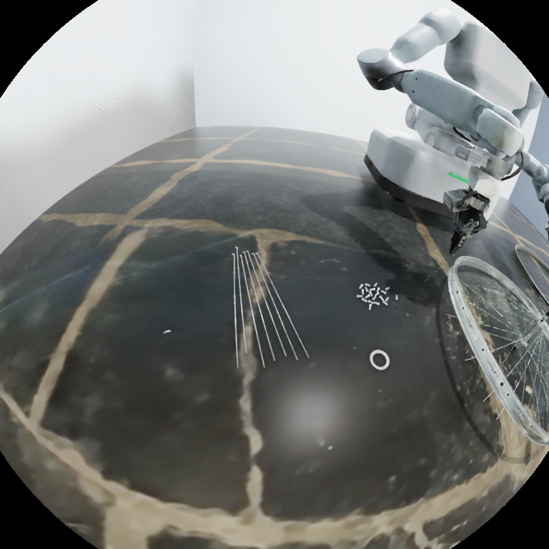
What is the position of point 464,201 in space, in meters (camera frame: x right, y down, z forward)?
(0.346, -0.132, 0.292)

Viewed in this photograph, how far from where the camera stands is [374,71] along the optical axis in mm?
349

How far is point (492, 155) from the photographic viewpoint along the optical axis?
8.65 inches

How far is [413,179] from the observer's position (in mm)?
622

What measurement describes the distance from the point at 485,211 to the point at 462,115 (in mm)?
194

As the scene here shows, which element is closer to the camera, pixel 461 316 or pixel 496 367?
pixel 496 367

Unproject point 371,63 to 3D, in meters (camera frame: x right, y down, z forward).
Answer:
(0.231, -0.502, 0.331)

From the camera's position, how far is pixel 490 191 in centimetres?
25.6

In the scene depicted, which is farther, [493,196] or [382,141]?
[382,141]

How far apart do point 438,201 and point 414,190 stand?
112mm

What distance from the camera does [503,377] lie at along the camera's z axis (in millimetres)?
194

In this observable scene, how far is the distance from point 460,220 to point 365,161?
75.6 centimetres

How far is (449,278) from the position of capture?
42.6 centimetres

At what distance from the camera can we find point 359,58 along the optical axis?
0.351m

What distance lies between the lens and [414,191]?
0.644 meters

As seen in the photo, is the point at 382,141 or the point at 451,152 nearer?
the point at 451,152

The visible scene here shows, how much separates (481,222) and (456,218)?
71mm
